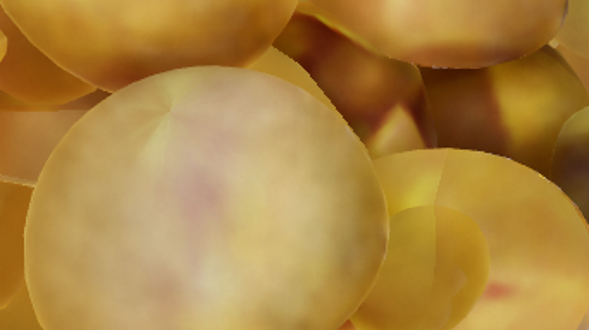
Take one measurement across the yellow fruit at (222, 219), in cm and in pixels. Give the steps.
True size ≈ 5.9 cm
Edges: (27, 284), (373, 169)
Size in the image = √((373 - 27)² + (284 - 169)²) = 365 px
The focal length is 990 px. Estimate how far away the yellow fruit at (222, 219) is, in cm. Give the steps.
Distance from the camera = focal length × true size / size in the image = 990 × 5.9 / 365 = 16.0 cm
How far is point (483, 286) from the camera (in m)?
0.170
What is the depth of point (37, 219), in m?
0.159
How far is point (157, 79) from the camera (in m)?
0.168
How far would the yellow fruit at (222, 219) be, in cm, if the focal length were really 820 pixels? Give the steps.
Distance from the camera = focal length × true size / size in the image = 820 × 5.9 / 365 = 13.3 cm
